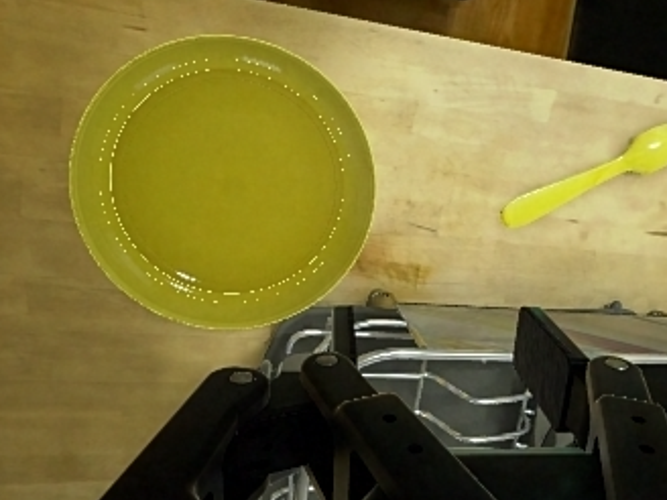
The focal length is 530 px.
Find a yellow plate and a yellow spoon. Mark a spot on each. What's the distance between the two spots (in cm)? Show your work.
Yellow plate: pixel (230, 157), depth: about 34.3 cm
Yellow spoon: pixel (653, 147), depth: about 40.2 cm
Difference in the image plane: about 30.7 cm
Depth difference = 40.2 - 34.3 = 5.9 cm
Distance = sqrt(difference in the image plane^2 + depth difference^2) = sqrt(30.7^2 + 5.9^2) = 31.3 cm
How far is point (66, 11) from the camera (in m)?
0.301
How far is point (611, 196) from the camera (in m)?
0.421
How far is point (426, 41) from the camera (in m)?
0.352
